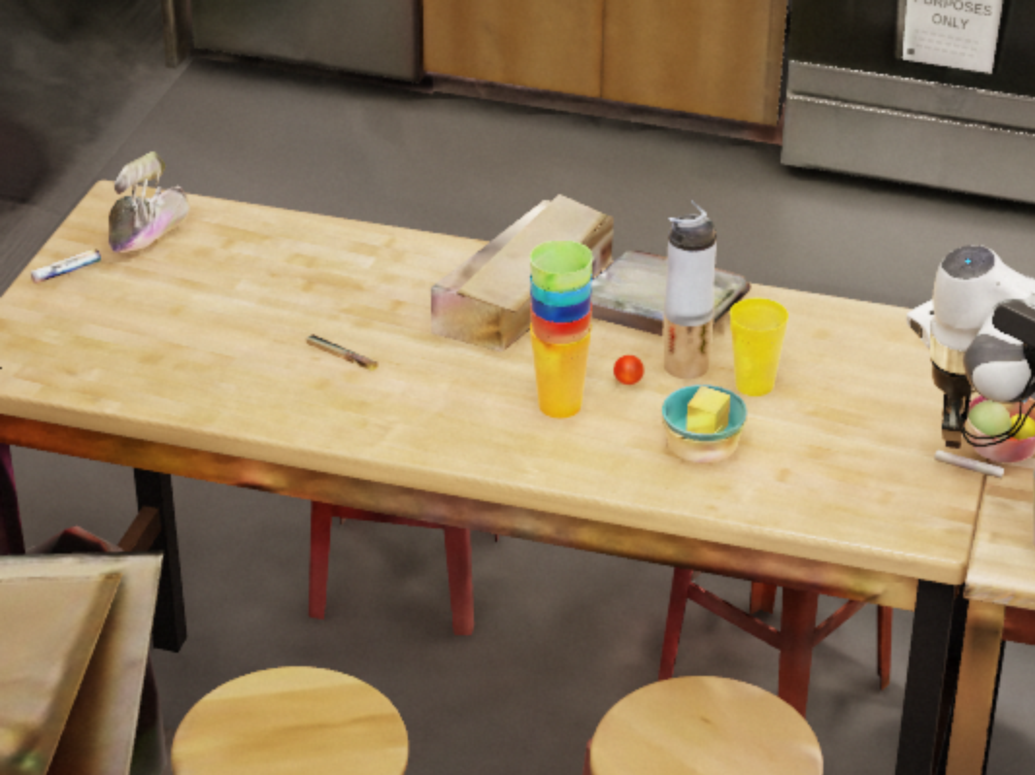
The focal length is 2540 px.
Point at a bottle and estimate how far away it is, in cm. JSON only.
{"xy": [692, 364], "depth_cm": 375.3}
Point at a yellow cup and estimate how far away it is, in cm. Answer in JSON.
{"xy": [754, 354], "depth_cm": 368.4}
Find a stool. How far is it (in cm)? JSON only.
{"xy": [799, 643], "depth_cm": 437.5}
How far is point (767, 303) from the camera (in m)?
3.722
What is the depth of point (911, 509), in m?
3.533
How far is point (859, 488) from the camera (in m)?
3.570
